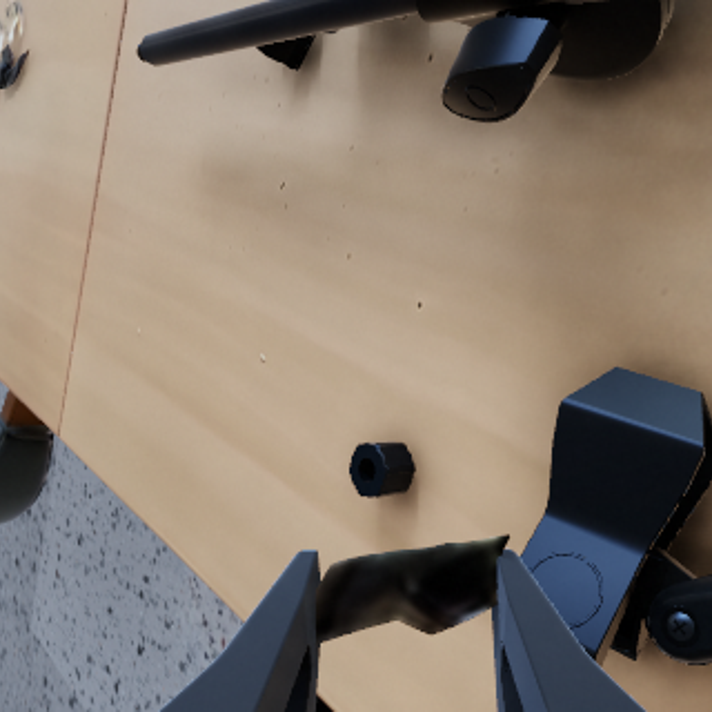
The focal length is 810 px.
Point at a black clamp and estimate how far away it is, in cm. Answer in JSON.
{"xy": [628, 588], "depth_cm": 20.4}
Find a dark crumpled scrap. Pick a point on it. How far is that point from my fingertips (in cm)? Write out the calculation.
Where the fingertips would meet: pixel (406, 575), depth ~ 13.6 cm
Dark crumpled scrap: pixel (399, 590), depth ~ 13.0 cm
Forward = object depth - fingertip depth = 13.0 - 13.6 = -0.6 cm
Right of the fingertips ~ -0.1 cm
Down from the fingertips ~ 0.1 cm
Distance = sqrt(forward**2 + right**2 + down**2) = sqrt((-0.6)**2 + (-0.1)**2 + 0.1**2) = 0.6 cm
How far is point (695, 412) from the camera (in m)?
0.21
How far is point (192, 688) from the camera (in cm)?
9.2
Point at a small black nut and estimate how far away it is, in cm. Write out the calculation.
Pixel: (372, 463)
Edges: (349, 472), (415, 467)
Apparent span = sqrt((415 - 349)**2 + (472 - 467)**2) = 66 px
Actual span ~ 2.5 cm
Distance from the camera = focal length * actual span / apparent span = 810 * 2.5 / 66 = 30.7 cm
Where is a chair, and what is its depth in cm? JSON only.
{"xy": [16, 455], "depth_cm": 80.0}
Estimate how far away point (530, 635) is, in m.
0.10
